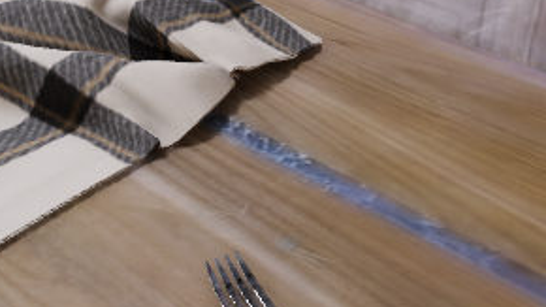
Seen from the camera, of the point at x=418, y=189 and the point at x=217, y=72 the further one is the point at x=217, y=72.
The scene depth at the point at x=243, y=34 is 604 millimetres.
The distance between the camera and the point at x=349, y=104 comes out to 547 millimetres.
